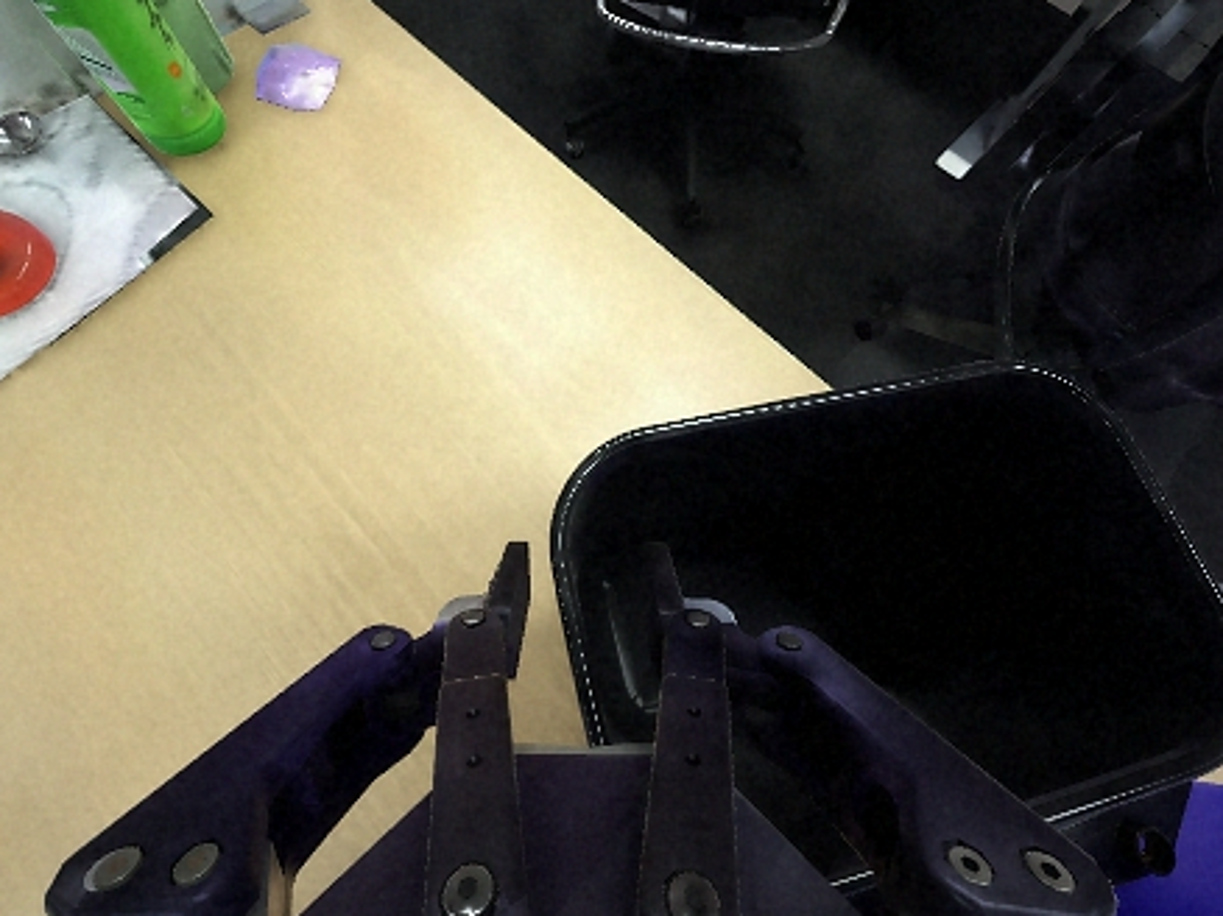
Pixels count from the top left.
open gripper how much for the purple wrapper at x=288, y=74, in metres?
I'd say 0.073 metres.
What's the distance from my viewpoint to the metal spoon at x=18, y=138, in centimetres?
That's 42.6 centimetres.
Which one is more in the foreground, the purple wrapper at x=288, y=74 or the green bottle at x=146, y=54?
The green bottle, I think.
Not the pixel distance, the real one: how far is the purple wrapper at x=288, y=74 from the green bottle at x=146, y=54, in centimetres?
Roughly 12.5 centimetres in a straight line.
